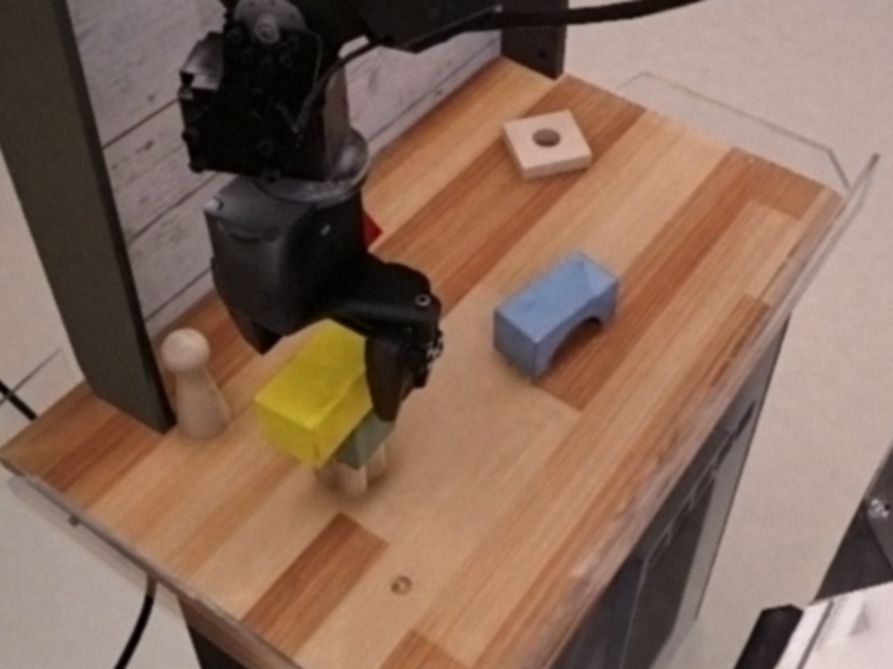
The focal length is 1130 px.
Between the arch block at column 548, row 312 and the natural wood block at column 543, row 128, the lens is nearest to the arch block.
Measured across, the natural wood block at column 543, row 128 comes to 4.5 cm.
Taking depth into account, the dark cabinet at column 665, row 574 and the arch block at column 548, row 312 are 22.5 cm apart.
